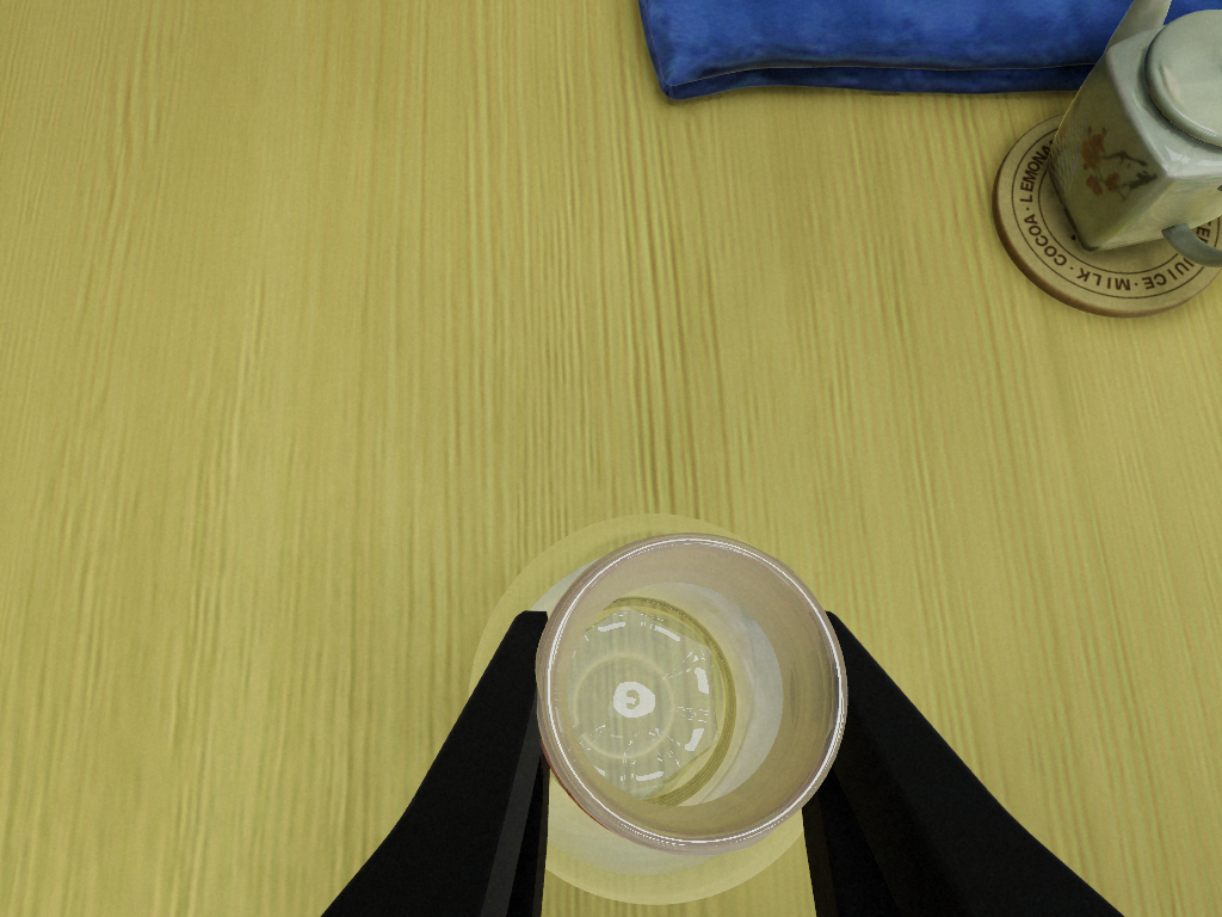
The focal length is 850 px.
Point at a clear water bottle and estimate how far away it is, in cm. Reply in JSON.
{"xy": [662, 670], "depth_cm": 27.8}
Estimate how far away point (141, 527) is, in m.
0.322
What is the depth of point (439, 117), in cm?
37.3
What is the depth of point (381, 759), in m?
0.298
